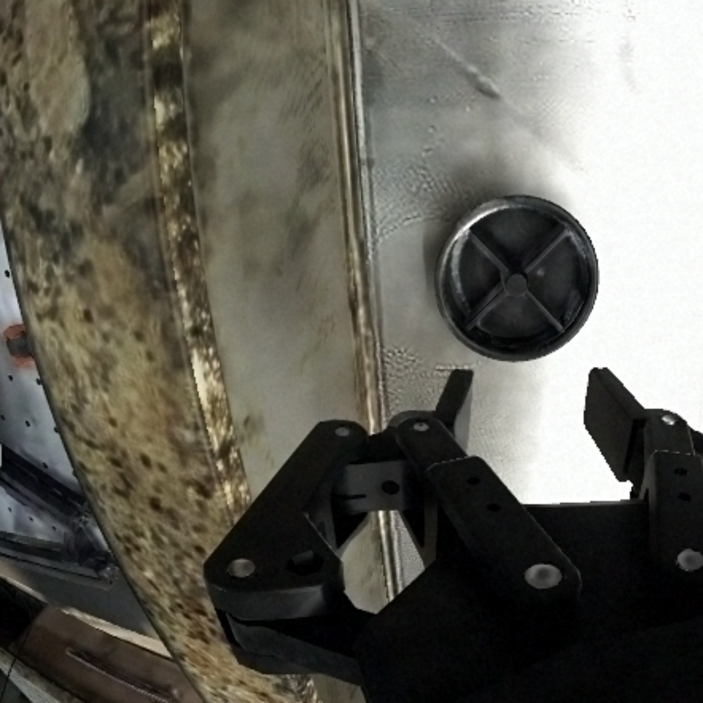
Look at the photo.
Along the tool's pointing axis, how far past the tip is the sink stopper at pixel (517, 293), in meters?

0.084 m

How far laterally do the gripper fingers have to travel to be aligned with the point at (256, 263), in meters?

0.101 m left

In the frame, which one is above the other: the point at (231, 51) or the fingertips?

the point at (231, 51)

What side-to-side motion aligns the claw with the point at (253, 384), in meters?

0.102 m left

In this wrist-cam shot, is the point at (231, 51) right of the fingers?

nope

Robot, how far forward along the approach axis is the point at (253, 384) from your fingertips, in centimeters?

1.6 cm

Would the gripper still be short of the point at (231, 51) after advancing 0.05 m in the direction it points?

nope

